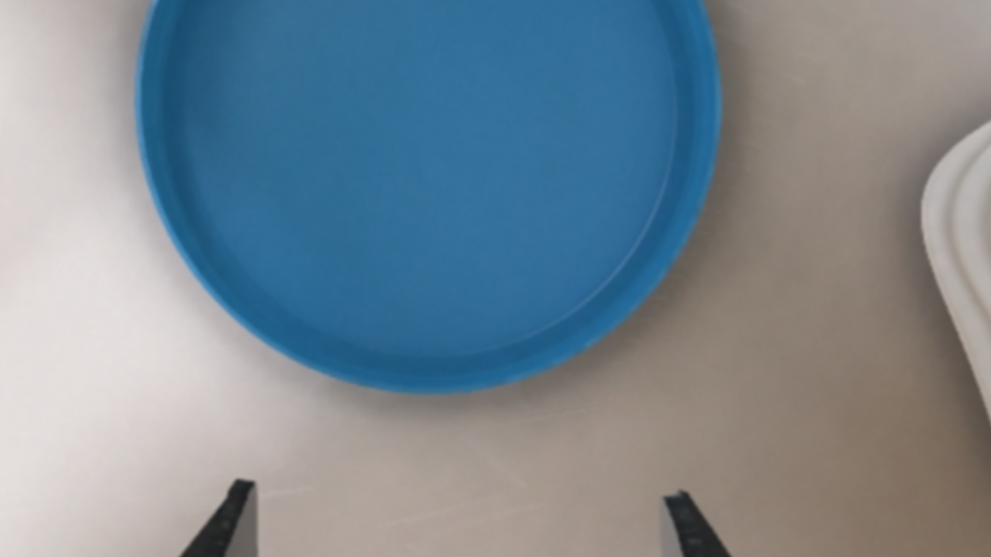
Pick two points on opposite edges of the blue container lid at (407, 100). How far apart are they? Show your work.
Physical size: about 13.6 cm
Edges: (134, 100), (721, 100)
Size in the image = 721 - 134 = 587 px
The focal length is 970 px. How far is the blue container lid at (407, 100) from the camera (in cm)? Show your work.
Distance = focal length * physical size / size in the image = 970 * 13.6 / 587 = 22.5 cm
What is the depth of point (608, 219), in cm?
23.7
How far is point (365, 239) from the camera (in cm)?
23.3
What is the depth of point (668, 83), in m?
0.237
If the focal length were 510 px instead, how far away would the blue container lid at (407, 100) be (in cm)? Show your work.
Distance = focal length * physical size / size in the image = 510 * 13.6 / 587 = 11.8 cm
